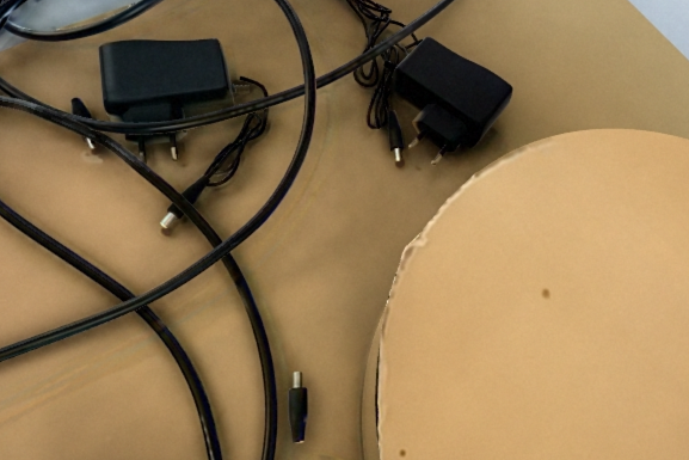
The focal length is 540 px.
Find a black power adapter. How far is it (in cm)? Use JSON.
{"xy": [447, 121], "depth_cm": 36.7}
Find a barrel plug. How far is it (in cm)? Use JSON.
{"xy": [296, 423], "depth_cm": 29.0}
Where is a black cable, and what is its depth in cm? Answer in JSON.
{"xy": [56, 118], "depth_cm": 31.5}
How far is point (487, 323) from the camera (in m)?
0.256
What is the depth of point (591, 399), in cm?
25.0
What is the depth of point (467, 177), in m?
0.379
